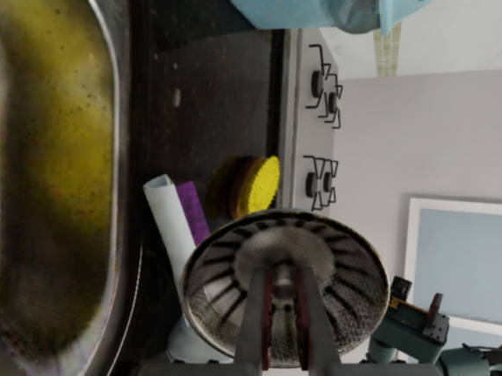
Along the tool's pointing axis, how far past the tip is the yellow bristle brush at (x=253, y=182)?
304 mm
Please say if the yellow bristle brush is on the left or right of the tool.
left
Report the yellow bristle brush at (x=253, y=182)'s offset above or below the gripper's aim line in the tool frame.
16 mm down
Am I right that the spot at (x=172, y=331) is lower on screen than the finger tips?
yes
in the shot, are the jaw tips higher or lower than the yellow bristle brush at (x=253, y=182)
lower
